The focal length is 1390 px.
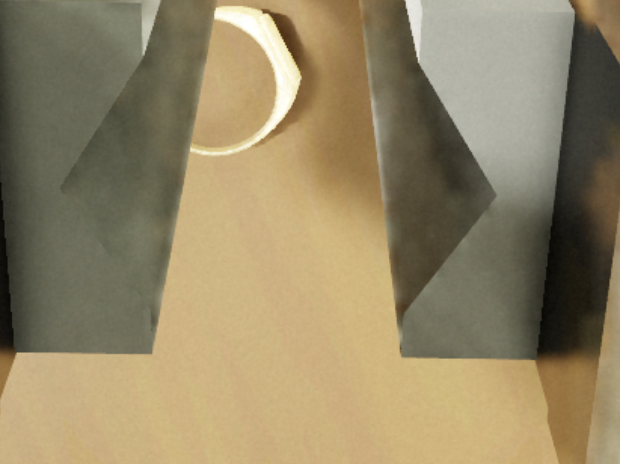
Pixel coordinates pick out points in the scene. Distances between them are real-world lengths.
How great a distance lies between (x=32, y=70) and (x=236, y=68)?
119 millimetres

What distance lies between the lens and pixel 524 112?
0.229 ft

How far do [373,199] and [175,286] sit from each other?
3.0 cm

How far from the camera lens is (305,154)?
0.622 ft

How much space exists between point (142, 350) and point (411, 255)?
0.02 meters

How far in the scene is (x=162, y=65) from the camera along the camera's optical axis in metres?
0.10

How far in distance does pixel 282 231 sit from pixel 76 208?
119mm

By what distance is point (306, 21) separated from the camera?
0.613ft

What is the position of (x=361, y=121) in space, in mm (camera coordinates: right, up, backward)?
(7, 15, -190)

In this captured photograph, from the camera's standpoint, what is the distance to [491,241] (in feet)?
0.24

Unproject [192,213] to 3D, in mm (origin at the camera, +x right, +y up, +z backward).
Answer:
(-16, 3, -189)

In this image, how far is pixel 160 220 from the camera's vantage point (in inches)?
3.28

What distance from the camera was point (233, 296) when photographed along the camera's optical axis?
191mm

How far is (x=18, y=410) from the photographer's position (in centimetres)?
19.1

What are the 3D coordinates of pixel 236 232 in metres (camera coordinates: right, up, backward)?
(-0.010, 0.000, -0.190)

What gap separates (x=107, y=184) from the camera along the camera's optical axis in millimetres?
78
